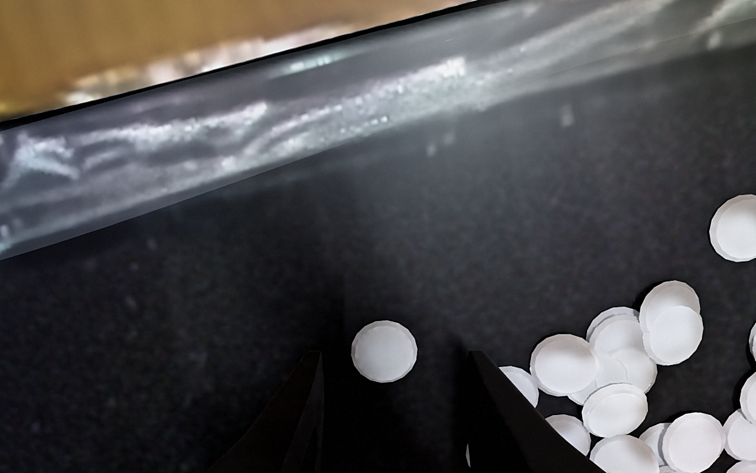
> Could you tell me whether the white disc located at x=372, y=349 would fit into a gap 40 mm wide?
Yes
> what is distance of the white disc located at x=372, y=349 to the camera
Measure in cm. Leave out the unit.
12.9
